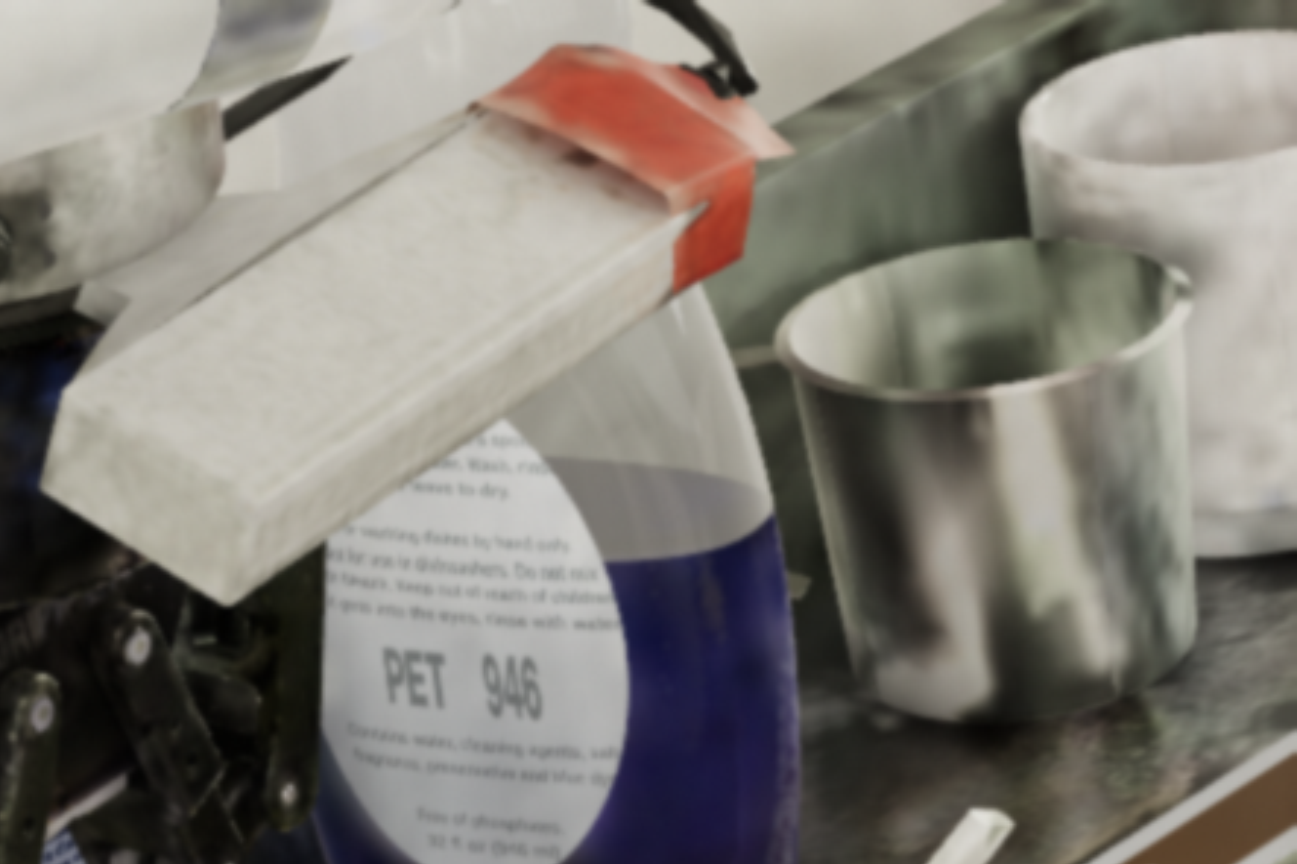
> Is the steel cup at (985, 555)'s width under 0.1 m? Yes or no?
Yes.
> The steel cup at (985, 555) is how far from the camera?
2.08 m.
